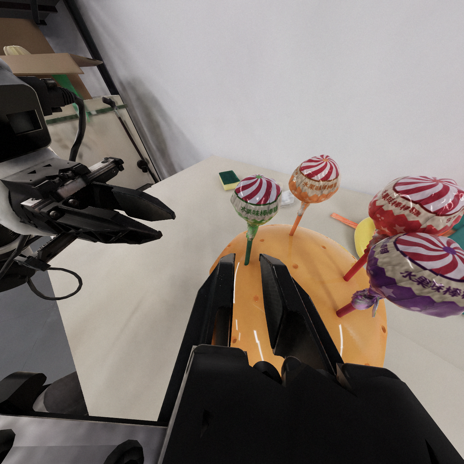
Q: Fingertips to pixel (207, 254): how far? Measure in centimetres.
A: 31.5
Q: Fingertips to pixel (244, 243): how far? Measure in centimetres.
A: 4.5
Q: Fingertips to pixel (413, 369): how far? Measure in centimetres.
A: 35.5
